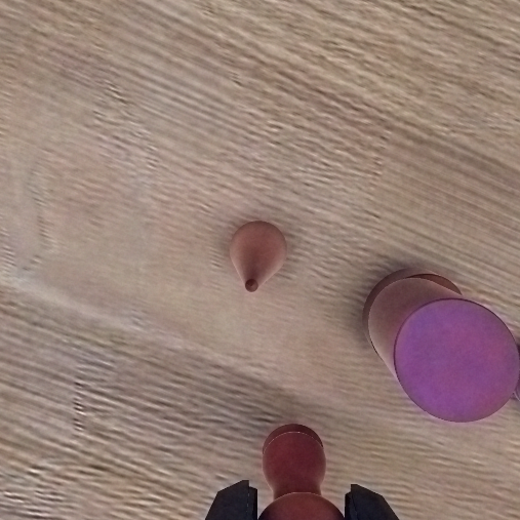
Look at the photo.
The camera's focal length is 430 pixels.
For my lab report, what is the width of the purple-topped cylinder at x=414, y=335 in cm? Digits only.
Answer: 3.7
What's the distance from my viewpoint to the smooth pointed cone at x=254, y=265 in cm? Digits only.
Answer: 12.4
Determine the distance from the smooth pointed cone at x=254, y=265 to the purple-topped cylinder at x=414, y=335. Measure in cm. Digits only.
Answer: 5.5
